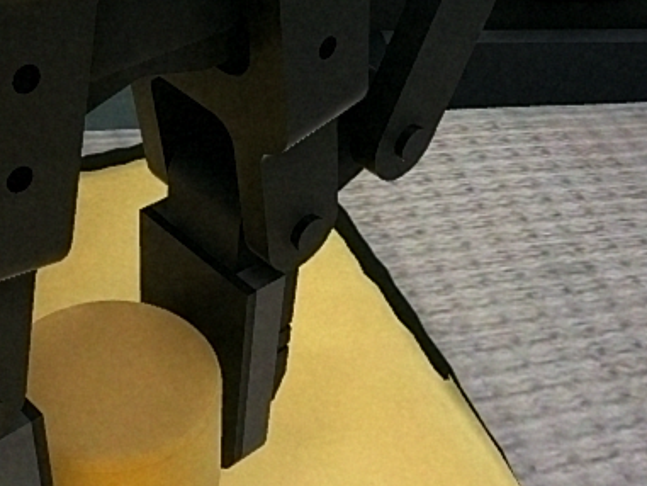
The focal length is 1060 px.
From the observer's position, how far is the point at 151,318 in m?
0.145

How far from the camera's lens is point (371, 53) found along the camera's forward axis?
1.421 ft

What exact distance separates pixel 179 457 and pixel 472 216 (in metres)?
0.212

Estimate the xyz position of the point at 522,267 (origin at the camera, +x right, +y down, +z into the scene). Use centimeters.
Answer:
(5.9, 0.7, 31.4)

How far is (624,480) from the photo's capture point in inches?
10.19

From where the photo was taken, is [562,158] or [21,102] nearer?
[21,102]

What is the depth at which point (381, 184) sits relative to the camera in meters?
0.337

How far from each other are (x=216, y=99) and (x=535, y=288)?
0.206 meters

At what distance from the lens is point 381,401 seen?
0.860 ft

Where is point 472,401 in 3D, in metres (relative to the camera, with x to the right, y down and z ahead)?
(0.039, 0.041, 0.272)

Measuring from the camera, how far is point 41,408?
13.1 cm

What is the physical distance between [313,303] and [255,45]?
7.25 inches

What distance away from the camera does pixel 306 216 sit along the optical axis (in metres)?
0.130

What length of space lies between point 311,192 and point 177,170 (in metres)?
0.019

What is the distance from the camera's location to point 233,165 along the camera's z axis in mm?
132

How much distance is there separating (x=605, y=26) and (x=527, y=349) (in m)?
0.201

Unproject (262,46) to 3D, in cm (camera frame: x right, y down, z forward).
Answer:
(-0.6, -1.9, 10.5)

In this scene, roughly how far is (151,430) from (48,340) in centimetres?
2.1

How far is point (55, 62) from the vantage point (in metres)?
0.083
